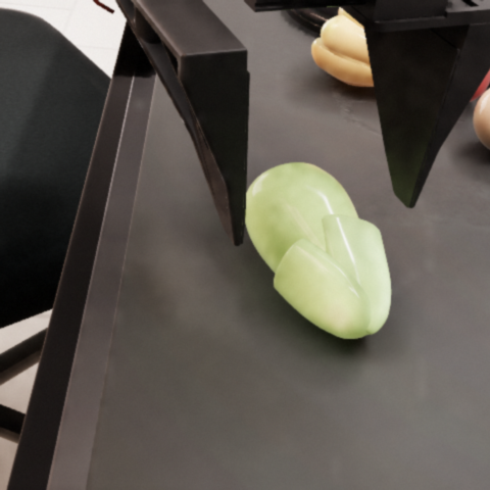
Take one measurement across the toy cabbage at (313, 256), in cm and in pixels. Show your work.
True size ≈ 4.4 cm
Opposite edges: (275, 289), (359, 218)
Size in the image = √((359 − 275)² + (289 − 218)²) = 110 px
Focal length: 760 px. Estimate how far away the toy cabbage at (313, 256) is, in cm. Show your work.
Depth = focal length × true size / size in the image = 760 × 4.4 / 110 = 30.4 cm
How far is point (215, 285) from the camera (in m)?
0.317
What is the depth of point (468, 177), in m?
0.412
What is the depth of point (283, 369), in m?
0.287
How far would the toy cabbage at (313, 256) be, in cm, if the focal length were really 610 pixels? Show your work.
Depth = focal length × true size / size in the image = 610 × 4.4 / 110 = 24.4 cm
